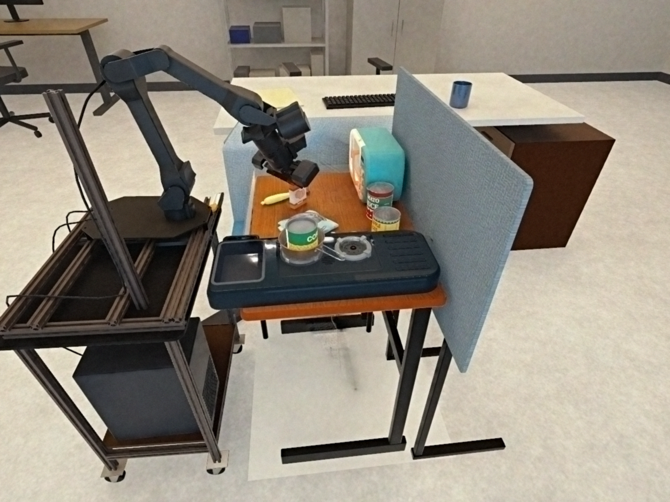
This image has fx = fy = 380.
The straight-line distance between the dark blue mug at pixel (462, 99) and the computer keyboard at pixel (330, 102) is 0.558 m.
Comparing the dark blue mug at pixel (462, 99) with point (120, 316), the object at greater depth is the dark blue mug at pixel (462, 99).
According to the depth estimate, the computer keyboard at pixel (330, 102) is 1.637 m from the camera.
